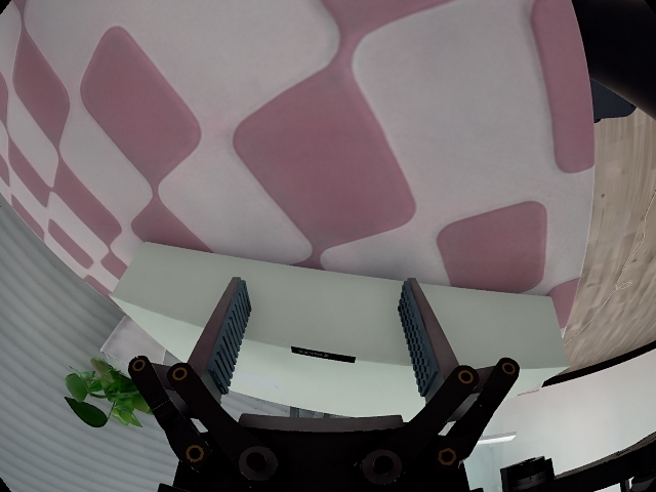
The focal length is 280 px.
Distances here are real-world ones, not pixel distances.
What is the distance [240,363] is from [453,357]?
0.505 feet

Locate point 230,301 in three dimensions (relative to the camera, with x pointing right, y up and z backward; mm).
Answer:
(-48, -28, -129)

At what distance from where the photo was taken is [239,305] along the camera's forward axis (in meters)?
0.135

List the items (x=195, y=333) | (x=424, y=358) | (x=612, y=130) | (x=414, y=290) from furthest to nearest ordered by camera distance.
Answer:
(x=612, y=130), (x=195, y=333), (x=414, y=290), (x=424, y=358)

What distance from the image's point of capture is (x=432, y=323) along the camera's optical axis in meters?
0.116

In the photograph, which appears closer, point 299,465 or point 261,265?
point 299,465

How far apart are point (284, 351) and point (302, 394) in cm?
12.1

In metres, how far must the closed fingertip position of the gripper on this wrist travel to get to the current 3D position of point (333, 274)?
0.012

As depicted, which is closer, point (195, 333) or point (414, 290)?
point (414, 290)

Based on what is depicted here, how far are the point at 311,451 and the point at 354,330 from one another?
8.4cm

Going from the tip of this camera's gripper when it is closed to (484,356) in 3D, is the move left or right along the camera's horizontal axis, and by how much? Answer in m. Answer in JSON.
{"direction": "right", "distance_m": 0.092}

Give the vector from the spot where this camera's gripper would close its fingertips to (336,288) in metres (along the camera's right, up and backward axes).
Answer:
(0.008, -0.005, -0.003)

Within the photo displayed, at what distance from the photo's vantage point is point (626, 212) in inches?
30.11

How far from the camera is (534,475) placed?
0.268 metres

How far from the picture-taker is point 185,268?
0.176m

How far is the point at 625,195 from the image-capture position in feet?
2.338

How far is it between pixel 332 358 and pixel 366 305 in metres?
0.038

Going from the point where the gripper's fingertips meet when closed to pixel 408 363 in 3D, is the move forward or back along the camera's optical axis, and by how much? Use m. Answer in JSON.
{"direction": "back", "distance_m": 0.031}

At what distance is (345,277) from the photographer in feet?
0.566

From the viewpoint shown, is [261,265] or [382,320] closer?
[382,320]

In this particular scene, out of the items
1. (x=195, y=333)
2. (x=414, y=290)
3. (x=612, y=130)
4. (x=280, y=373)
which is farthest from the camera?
(x=612, y=130)

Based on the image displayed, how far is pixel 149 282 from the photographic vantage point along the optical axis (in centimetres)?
16.7

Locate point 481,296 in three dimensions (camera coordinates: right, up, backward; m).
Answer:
(0.100, -0.033, -0.160)

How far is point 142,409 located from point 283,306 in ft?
1.002

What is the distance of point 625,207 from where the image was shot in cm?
75.1

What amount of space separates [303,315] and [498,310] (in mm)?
124

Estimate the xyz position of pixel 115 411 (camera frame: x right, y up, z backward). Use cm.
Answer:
(-34.2, -26.6, -29.4)
